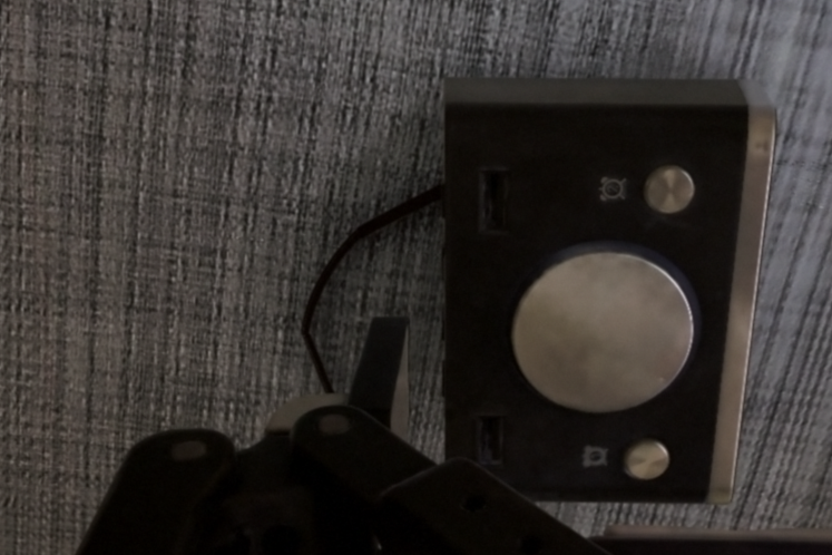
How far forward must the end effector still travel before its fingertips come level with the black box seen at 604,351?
0.8 cm
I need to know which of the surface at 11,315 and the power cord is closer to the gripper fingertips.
the power cord
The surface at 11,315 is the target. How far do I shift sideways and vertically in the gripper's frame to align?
left 17.5 cm; down 3.1 cm
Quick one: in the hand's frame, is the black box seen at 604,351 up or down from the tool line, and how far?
down 0.8 cm
